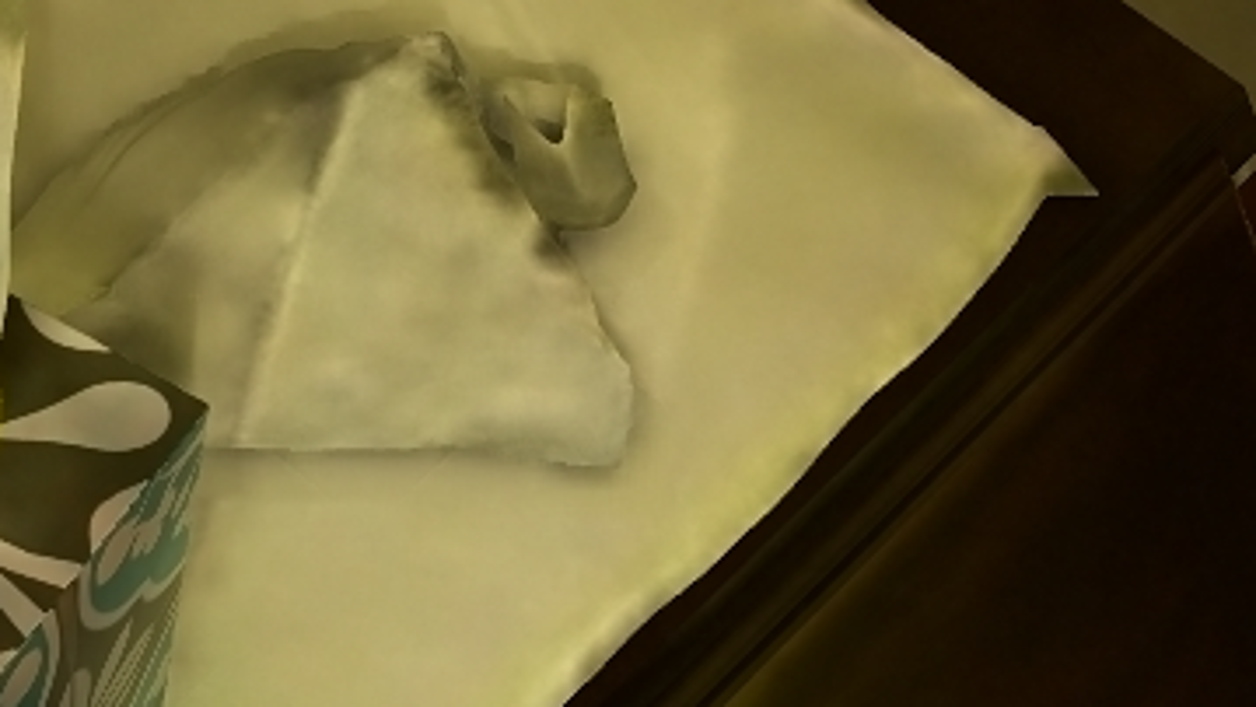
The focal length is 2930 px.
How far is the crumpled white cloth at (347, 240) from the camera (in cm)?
72.7
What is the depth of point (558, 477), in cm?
72.3
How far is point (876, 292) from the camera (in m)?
0.767
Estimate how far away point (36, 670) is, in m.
0.544
